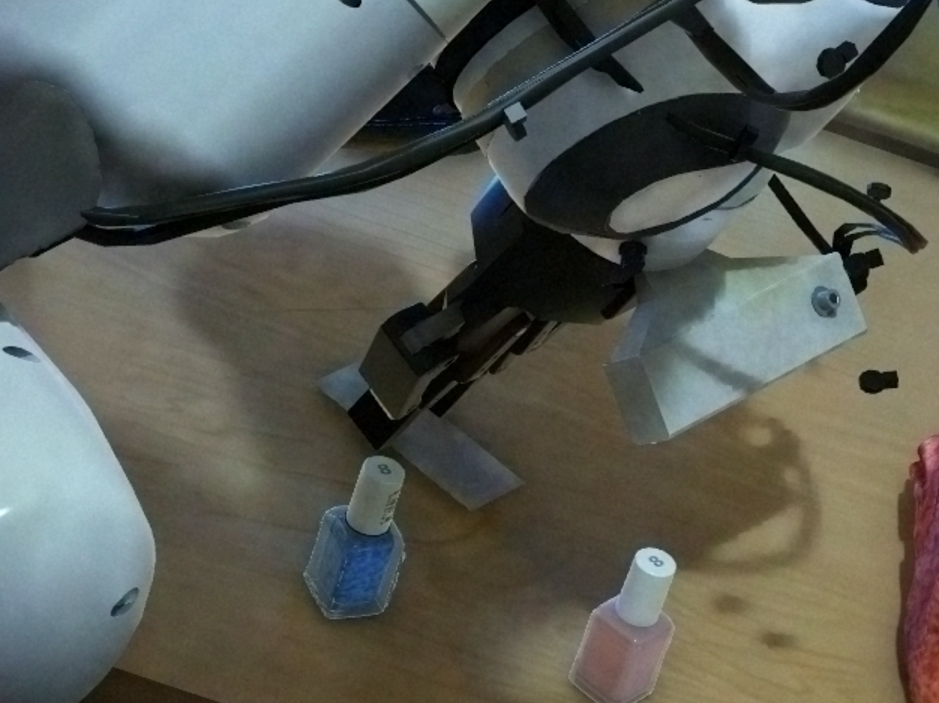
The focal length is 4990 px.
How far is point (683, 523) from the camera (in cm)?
212.6
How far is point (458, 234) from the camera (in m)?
2.25
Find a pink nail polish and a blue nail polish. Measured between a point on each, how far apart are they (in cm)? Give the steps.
Pink nail polish: at (606, 652), depth ≈ 200.2 cm
Blue nail polish: at (342, 567), depth ≈ 199.2 cm
Difference in the image plane ≈ 11.1 cm
Depth difference = 200.2 − 199.2 = 1.0 cm
Distance = √(difference in the image plane² + depth difference²) = √(11.1² + 1.0²) = 11.1 cm
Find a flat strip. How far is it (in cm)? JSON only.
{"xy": [456, 477], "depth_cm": 209.4}
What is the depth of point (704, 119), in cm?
183.3
